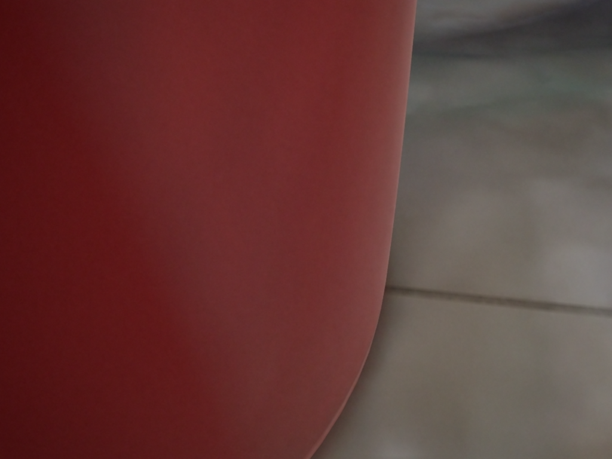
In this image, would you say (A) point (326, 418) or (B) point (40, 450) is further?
(A) point (326, 418)

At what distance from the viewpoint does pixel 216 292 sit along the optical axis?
99mm

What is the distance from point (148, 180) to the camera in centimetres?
7.6

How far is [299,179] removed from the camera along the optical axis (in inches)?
4.06

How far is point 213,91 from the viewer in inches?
3.02

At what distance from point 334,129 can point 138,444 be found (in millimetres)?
64

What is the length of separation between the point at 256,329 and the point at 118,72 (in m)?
0.062

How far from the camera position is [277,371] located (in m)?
0.133

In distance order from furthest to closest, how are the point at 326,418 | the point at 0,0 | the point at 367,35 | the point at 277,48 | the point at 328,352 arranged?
the point at 326,418, the point at 328,352, the point at 367,35, the point at 277,48, the point at 0,0

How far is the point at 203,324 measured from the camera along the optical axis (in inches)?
3.99

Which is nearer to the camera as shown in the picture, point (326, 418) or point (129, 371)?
point (129, 371)

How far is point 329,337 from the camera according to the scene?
0.497 ft

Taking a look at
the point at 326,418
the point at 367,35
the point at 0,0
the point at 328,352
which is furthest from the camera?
the point at 326,418

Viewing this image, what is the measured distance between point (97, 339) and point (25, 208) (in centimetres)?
2.6

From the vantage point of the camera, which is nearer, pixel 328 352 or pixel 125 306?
pixel 125 306

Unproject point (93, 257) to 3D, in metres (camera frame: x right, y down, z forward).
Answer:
(-0.026, 0.003, 0.076)

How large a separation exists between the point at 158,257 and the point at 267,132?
23 millimetres

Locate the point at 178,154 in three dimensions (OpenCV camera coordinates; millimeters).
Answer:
(-16, -9, 77)

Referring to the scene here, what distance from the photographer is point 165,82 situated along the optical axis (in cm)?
7.0

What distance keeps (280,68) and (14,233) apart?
0.040 m

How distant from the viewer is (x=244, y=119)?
0.275 feet

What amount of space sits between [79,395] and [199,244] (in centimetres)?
2.8

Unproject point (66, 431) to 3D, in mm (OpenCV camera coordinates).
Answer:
(-36, 30, 94)
